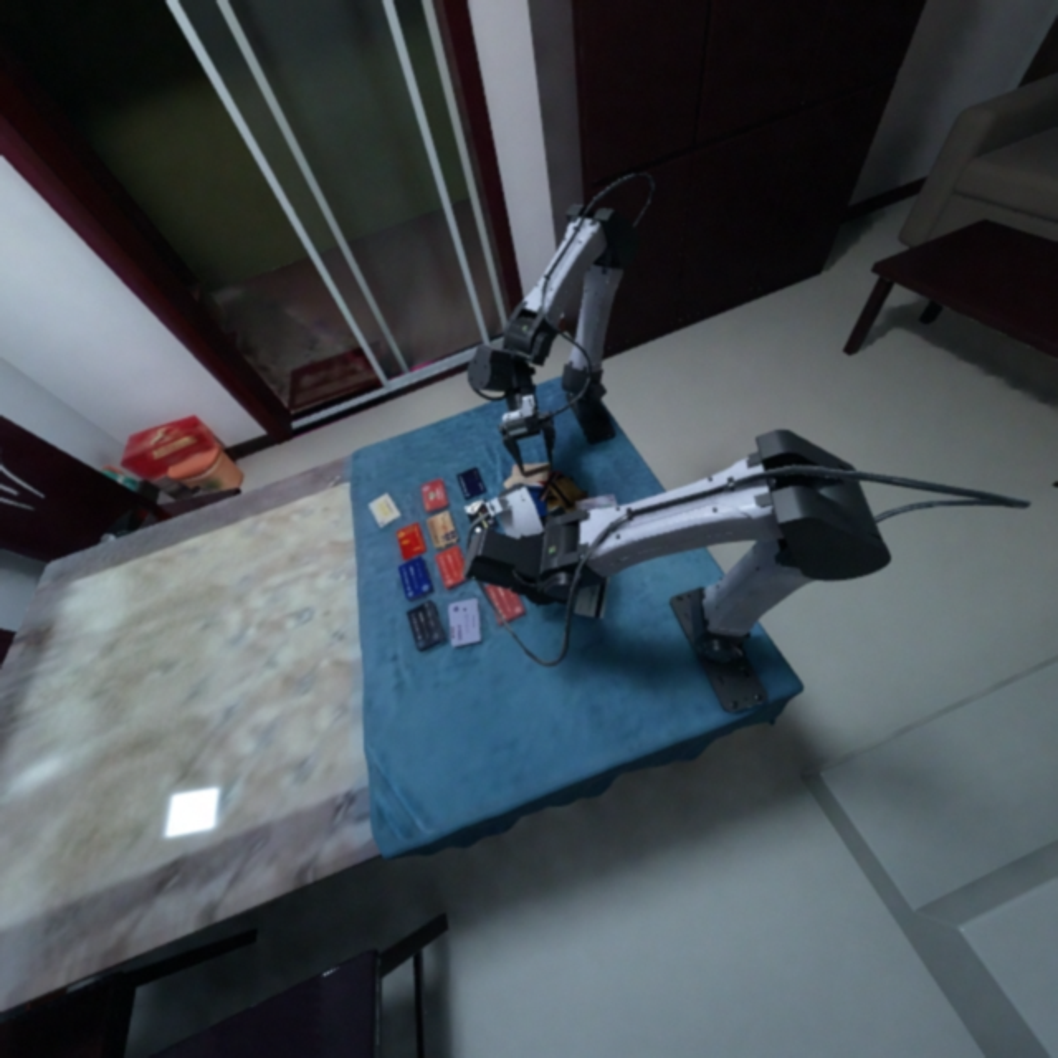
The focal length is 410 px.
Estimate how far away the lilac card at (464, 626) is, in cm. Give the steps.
Real span ≈ 8.1 cm
Edges: (462, 601), (466, 642)
Span in the image = sqrt((466 - 462)^2 + (642 - 601)^2) = 41 px
Distance from the camera = focal length * real span / span in the image = 410 * 8.1 / 41 = 81.0 cm
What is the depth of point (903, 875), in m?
0.94
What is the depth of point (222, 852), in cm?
65.7
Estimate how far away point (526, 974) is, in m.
1.06
